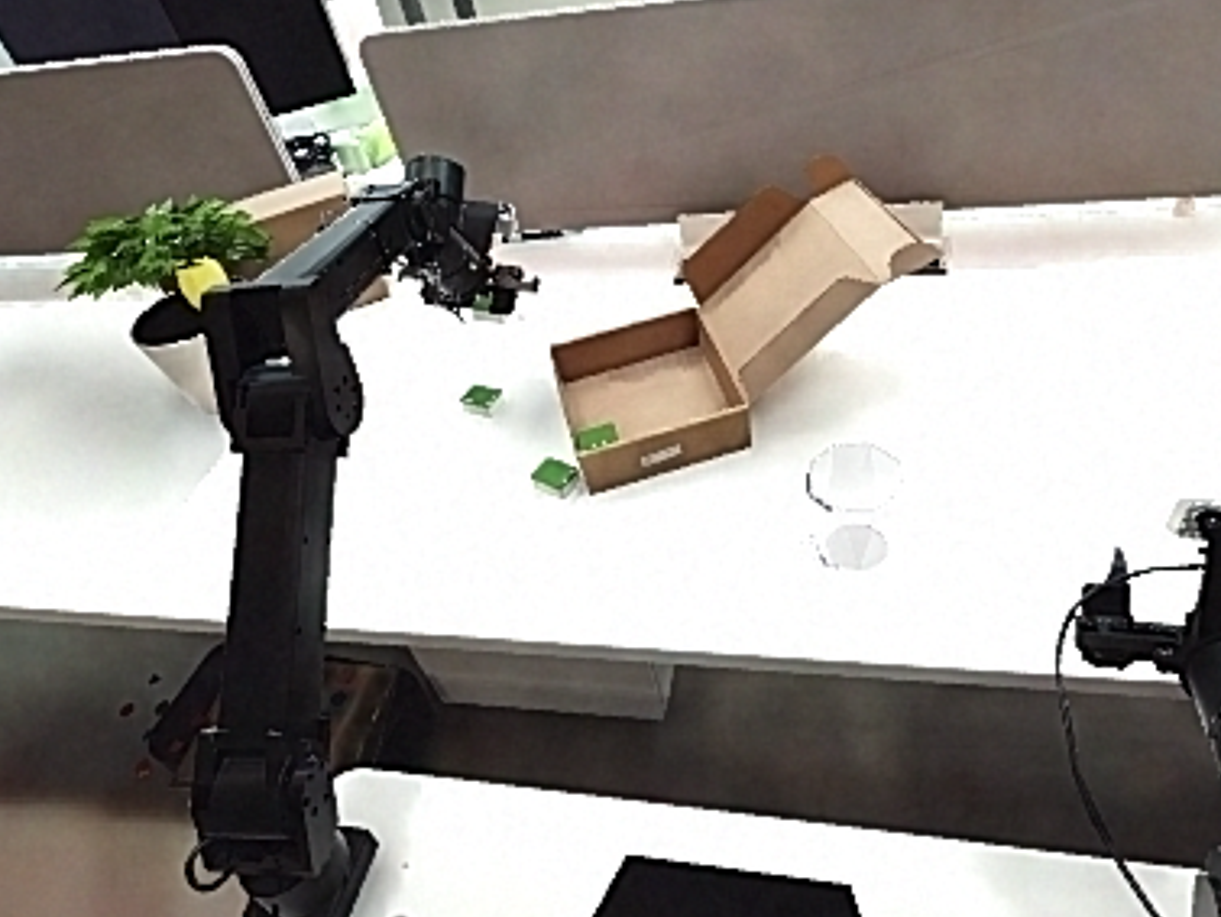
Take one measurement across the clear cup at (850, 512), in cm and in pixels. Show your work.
Actual span ≈ 11.3 cm
Edges: (841, 569), (863, 444)
Span in the image = sqrt((863 - 841)^2 + (569 - 444)^2) = 127 px
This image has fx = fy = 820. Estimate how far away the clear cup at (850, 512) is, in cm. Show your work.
Depth = focal length * actual span / span in the image = 820 * 11.3 / 127 = 73.0 cm
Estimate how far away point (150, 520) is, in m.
0.949
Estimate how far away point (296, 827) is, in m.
0.541
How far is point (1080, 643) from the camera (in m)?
0.535
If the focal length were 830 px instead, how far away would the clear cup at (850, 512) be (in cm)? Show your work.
Depth = focal length * actual span / span in the image = 830 * 11.3 / 127 = 73.9 cm
